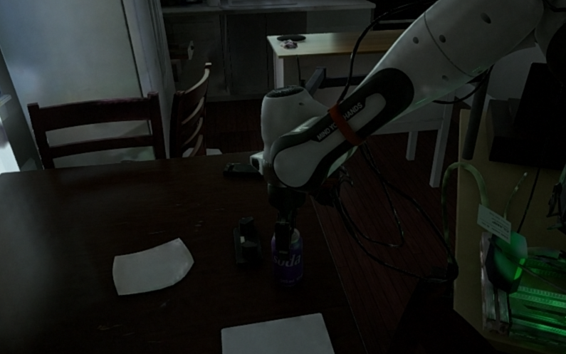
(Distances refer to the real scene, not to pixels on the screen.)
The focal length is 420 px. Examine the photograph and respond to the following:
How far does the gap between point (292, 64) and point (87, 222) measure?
4.501ft

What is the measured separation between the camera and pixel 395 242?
7.341ft

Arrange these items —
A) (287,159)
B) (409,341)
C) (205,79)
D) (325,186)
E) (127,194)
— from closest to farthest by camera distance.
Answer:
(287,159), (409,341), (325,186), (127,194), (205,79)

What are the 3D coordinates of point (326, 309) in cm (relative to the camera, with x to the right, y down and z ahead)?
(8.9, 27.0, 87.2)

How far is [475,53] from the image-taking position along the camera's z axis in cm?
49.9

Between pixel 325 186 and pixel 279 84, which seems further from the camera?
pixel 279 84

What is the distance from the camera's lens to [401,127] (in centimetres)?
246.2

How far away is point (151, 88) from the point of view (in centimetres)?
256.6

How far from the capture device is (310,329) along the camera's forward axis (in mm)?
820

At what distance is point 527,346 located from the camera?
770 millimetres

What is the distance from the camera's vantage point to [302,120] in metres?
0.72

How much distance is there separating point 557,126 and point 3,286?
1595 mm

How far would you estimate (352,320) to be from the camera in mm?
847

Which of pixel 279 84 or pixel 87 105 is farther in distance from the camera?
pixel 279 84

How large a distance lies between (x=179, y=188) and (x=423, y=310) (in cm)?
85.5

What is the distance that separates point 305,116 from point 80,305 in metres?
0.62

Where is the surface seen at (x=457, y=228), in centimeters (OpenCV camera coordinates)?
(44.3, 13.0, 107.2)
